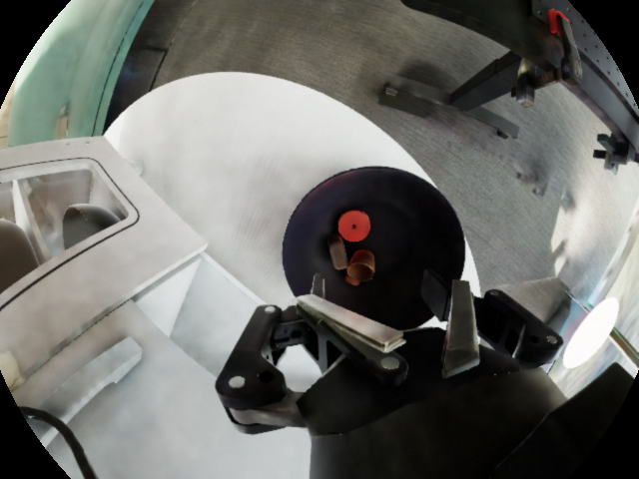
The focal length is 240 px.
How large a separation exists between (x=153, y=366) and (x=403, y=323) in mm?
229

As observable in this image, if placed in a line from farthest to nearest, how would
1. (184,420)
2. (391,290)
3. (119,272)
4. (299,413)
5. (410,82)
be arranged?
(410,82) → (391,290) → (119,272) → (184,420) → (299,413)

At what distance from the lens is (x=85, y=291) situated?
0.103 meters

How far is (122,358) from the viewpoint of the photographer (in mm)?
84

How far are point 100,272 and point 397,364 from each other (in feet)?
0.642

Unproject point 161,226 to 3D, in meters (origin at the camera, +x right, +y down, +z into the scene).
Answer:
(-0.159, -0.014, 0.202)

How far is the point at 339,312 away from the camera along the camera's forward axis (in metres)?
0.091

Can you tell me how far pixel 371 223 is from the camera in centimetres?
25.7

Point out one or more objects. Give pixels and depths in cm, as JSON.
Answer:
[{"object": "red disc", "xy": [352, 216], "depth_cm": 24.6}, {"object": "orange toy cup", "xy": [357, 266], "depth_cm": 26.9}, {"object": "rounded oblong block", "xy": [336, 258], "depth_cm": 25.0}]

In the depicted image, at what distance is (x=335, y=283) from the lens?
0.275 metres

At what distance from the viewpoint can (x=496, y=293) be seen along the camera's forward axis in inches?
4.07

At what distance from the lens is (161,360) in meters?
0.117

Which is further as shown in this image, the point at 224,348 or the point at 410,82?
the point at 410,82

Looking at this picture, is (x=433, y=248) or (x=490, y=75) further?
(x=490, y=75)

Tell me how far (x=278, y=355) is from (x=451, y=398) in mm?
91

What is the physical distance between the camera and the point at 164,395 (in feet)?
0.329

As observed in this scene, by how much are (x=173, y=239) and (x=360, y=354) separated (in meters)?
0.208

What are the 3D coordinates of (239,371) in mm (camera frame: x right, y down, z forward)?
(-27, 44, 68)
